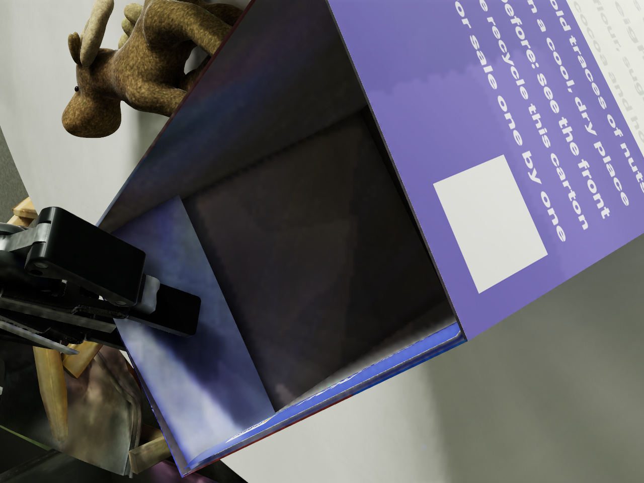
point-to-point distance point (75,210)–point (496,123) (m) ... 0.668
point (142,234) to point (496,123) depth separation (m) ... 0.159
point (505,421) observed depth (m) ... 0.691
depth reading for point (455,344) (m) ... 0.386
Distance (point (142,234), point (455,344)) (m) ... 0.238
distance from point (569,171) to point (217,249) (m) ... 0.238
point (75,210) or point (569,171) farther away ... point (75,210)
point (217,249) camera distance (m) ... 0.601
